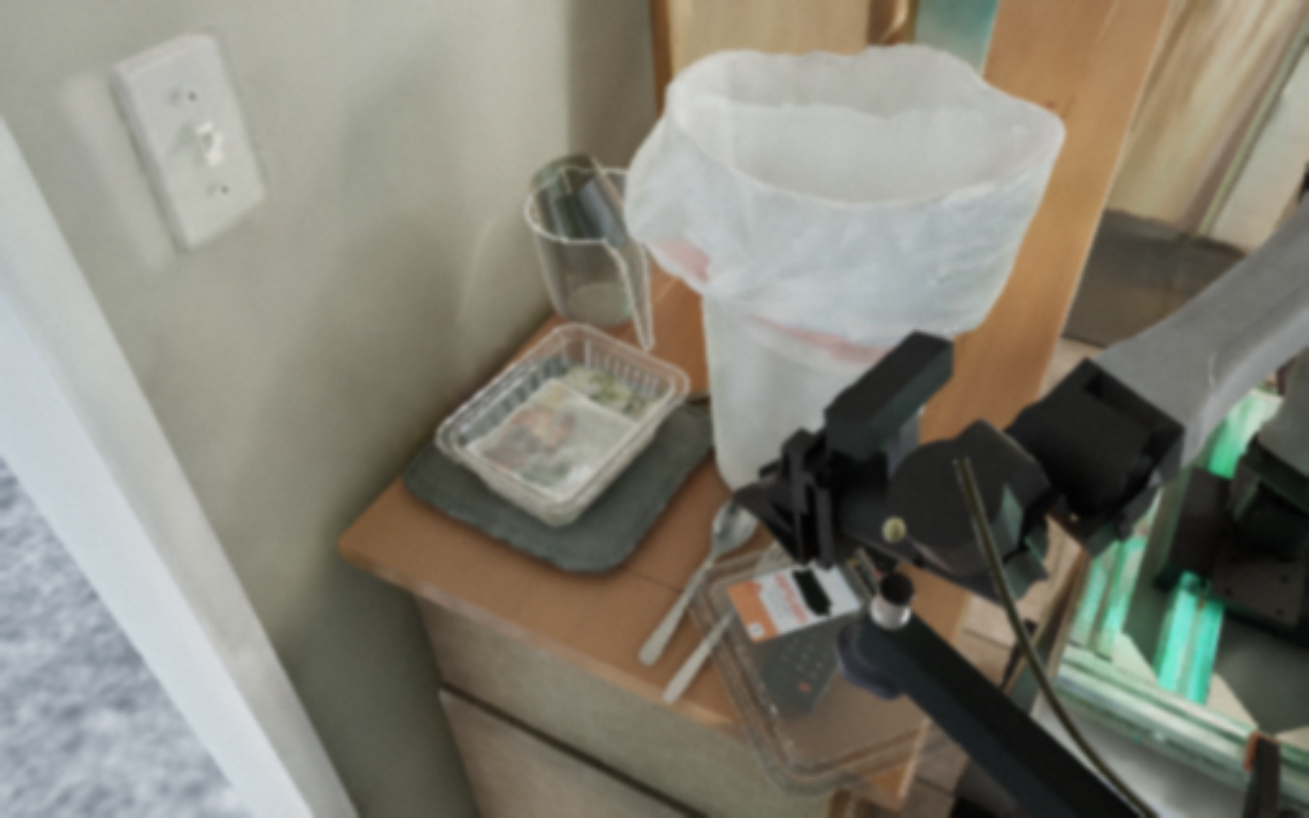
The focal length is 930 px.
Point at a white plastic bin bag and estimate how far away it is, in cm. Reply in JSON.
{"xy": [913, 167], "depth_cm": 68.7}
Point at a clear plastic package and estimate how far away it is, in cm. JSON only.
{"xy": [671, 389], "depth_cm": 78.1}
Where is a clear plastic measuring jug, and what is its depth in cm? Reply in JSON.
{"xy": [599, 297], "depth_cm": 91.0}
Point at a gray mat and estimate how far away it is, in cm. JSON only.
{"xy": [671, 456], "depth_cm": 81.0}
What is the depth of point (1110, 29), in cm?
150.0
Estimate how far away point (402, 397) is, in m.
0.83
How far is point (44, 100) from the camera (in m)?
0.46
